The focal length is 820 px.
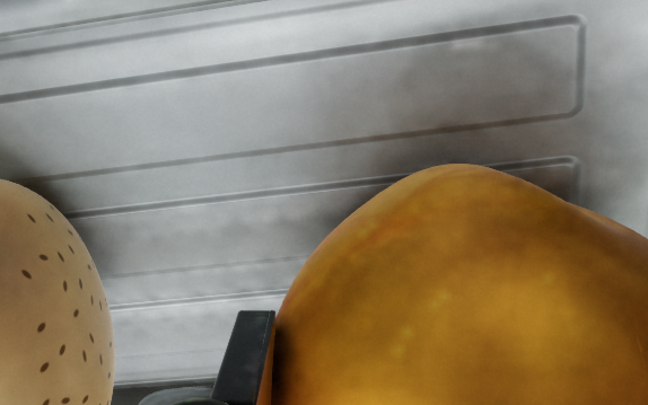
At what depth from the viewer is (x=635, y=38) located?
6.13 inches

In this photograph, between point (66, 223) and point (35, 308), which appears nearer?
point (35, 308)

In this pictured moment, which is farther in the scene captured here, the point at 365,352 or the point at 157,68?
the point at 157,68

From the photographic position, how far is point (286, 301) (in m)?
0.157

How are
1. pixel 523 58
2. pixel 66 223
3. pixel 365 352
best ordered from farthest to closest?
pixel 66 223, pixel 523 58, pixel 365 352

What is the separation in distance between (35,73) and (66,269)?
0.041 m

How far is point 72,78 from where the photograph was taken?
168 mm

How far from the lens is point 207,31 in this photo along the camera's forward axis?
0.521 ft

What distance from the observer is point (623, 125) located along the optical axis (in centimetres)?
17.0

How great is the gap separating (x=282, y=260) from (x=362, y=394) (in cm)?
7.4

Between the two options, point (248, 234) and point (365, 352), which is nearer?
point (365, 352)

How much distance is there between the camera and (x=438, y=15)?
154mm

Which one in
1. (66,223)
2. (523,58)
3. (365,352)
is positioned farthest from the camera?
(66,223)

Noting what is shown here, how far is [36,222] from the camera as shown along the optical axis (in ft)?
0.547

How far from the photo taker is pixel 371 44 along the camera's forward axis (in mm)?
159

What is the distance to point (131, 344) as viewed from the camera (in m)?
0.231

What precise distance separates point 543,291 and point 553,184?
0.178ft

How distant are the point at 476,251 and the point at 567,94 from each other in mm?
48

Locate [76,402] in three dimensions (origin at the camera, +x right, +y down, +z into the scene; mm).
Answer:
(-49, 40, 162)

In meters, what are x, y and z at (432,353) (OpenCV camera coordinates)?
(0.018, 0.025, 0.133)

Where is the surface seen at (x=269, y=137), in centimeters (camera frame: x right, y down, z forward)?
(-1.2, -1.4, 17.6)

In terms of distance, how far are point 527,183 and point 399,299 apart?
0.033 metres

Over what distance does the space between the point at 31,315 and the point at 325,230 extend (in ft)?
0.234
